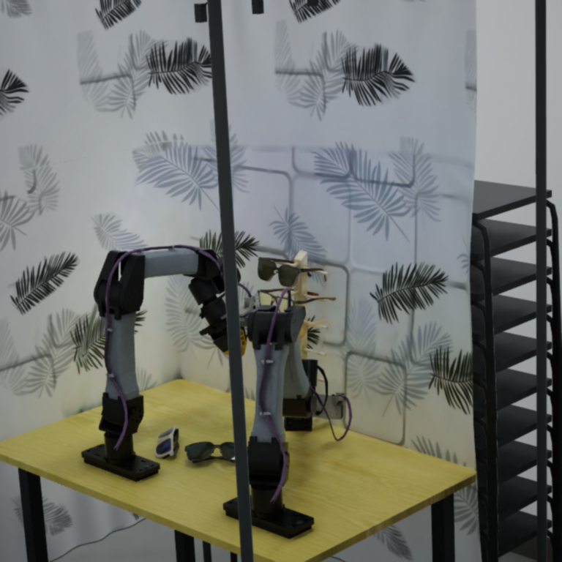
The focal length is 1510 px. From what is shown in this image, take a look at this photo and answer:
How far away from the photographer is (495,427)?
3.32 m

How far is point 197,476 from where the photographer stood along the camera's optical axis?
326.9cm

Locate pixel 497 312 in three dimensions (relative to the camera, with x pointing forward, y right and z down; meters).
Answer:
(3.434, 0.495, 0.071)

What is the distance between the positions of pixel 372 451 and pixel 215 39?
1.27 metres

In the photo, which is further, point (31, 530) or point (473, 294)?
point (31, 530)

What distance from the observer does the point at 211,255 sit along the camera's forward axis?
338.5cm

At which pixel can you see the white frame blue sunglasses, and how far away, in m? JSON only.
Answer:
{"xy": [167, 448], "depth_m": 3.374}

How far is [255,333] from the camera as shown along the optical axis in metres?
3.00

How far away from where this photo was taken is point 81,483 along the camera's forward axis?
10.698 feet

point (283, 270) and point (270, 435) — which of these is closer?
point (270, 435)

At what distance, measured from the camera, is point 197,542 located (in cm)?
466.6

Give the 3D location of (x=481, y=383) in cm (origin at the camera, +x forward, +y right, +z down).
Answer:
(331.7, 44.1, 22.5)

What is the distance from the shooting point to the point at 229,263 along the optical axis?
2482 mm

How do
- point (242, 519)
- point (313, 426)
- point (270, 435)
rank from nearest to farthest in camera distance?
point (242, 519)
point (270, 435)
point (313, 426)

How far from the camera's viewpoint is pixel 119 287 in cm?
321.9

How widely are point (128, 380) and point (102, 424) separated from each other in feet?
0.41

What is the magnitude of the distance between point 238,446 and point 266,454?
416 millimetres

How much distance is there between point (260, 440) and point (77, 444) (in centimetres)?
66.2
